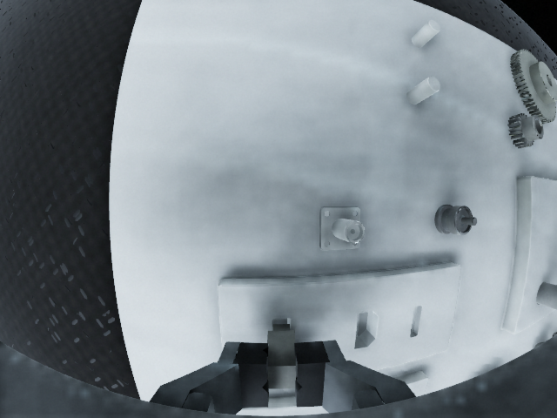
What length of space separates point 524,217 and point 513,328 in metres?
0.07

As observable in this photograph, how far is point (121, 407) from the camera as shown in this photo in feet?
0.10

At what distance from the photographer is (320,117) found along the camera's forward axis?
0.11 metres

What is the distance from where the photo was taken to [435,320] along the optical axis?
0.10 meters

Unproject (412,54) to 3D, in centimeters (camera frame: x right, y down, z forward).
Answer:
(7.3, -8.4, 11.0)

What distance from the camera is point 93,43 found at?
0.326 feet

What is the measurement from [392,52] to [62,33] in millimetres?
200

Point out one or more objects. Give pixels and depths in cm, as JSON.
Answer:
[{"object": "dark grey stepped cylinder", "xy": [459, 225], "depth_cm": 9.9}, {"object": "small grey gear", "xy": [525, 125], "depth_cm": 10.5}, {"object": "large grey gear", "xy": [542, 104], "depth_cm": 11.2}]

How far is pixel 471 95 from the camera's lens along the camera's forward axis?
0.11 m

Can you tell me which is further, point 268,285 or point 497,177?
point 497,177

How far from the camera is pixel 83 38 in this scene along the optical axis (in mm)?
98

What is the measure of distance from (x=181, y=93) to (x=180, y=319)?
0.10 m

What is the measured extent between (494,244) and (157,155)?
18.7 centimetres

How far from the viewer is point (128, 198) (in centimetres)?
9.8

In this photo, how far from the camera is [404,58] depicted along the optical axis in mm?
110

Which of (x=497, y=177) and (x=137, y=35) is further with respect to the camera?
(x=497, y=177)

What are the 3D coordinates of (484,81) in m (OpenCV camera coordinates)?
(0.133, -0.082, 0.116)
